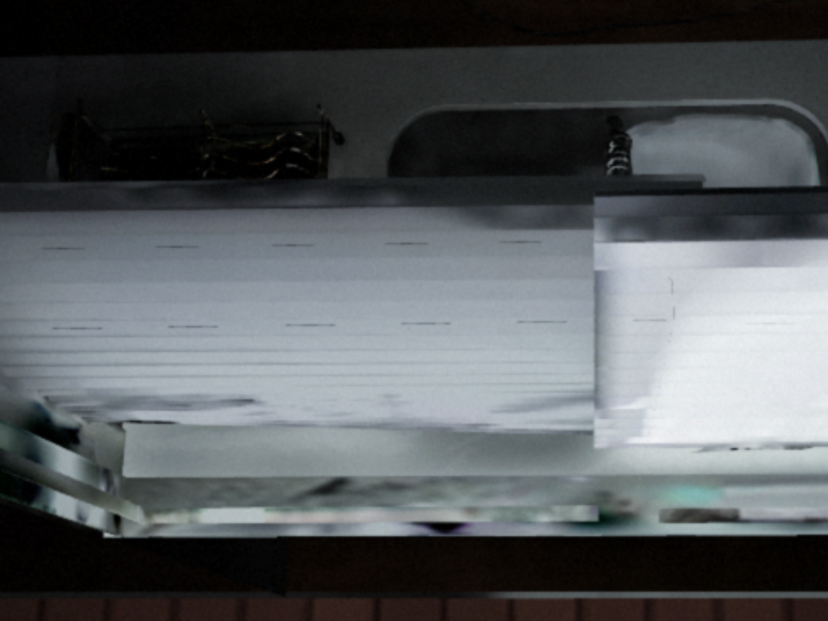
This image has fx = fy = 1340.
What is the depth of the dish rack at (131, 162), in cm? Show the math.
True span ≈ 42.9 cm
Opposite edges: (48, 140), (345, 140)
Span in the image = 345 − 48 = 297 px
Distance = focal length × true span ÷ span in the image = 1340 × 42.9 ÷ 297 = 193.6 cm
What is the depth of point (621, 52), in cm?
210.0
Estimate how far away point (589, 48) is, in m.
2.105
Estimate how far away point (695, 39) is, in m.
3.103
